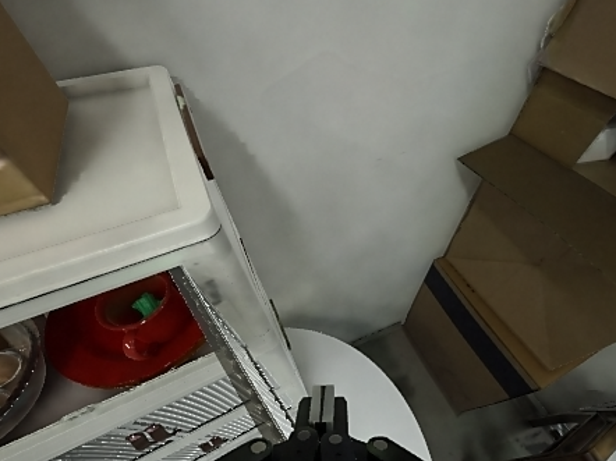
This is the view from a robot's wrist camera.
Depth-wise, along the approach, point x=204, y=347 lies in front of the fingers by 26 cm.
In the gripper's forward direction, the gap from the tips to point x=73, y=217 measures 6 cm.
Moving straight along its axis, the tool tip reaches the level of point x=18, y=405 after 17 cm.
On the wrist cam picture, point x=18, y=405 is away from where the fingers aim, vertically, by 10 cm down.
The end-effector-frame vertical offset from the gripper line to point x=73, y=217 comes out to 11 cm up.
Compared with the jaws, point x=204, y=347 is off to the left.
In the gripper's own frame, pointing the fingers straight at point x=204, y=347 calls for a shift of 20 cm left and 7 cm down.
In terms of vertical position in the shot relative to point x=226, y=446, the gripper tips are further up.
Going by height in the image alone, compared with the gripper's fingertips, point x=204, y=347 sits higher.
